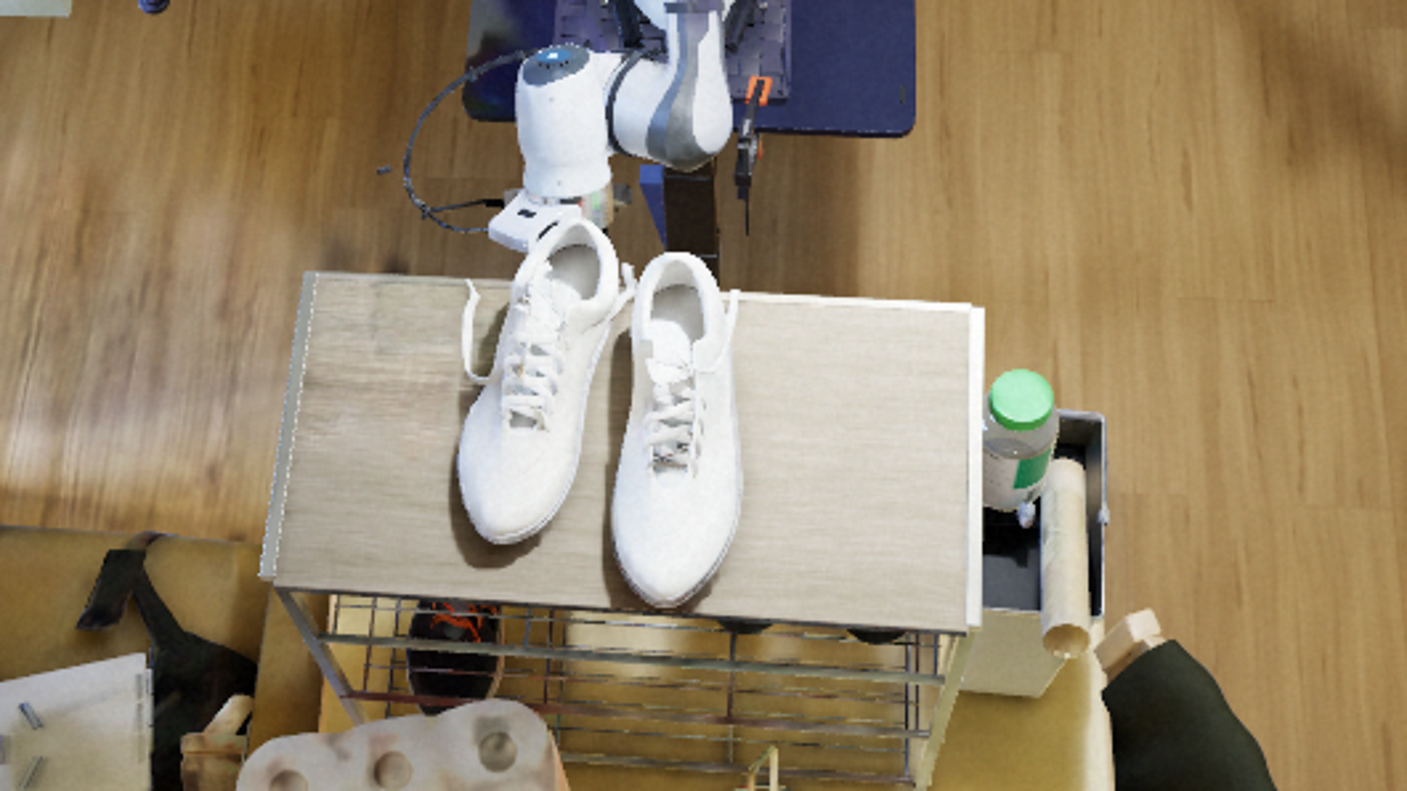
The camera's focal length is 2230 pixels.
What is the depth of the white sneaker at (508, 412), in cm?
197.4
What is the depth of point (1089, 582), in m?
2.204
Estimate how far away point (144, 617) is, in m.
2.909
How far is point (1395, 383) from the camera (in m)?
3.426
